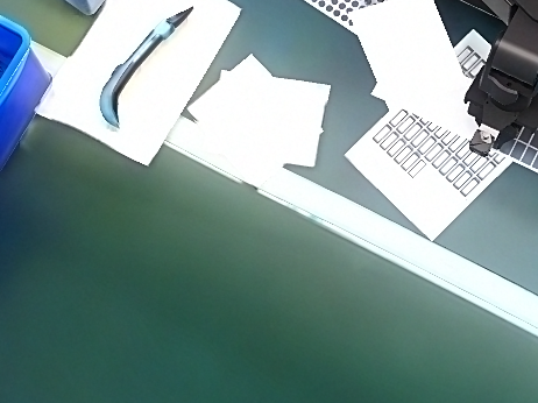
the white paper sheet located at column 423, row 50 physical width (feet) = 0.4
